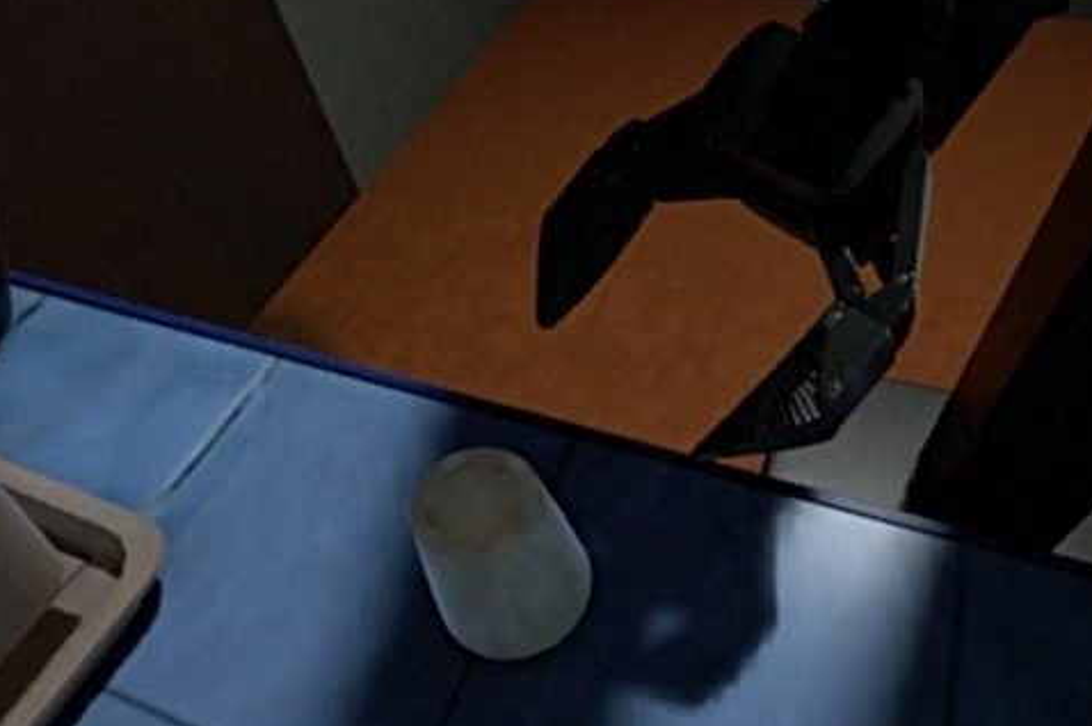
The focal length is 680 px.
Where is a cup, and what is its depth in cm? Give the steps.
Pixel: (487, 510)
Opposite edges: (431, 586), (564, 519)
Span in the image = sqrt((564 - 431)^2 + (586 - 519)^2) = 149 px
True span: about 6.0 cm
Distance from the camera = focal length * true span / span in the image = 680 * 6.0 / 149 = 27.4 cm
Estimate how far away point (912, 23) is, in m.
0.232
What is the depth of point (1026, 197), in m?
1.776
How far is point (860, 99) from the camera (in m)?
0.235
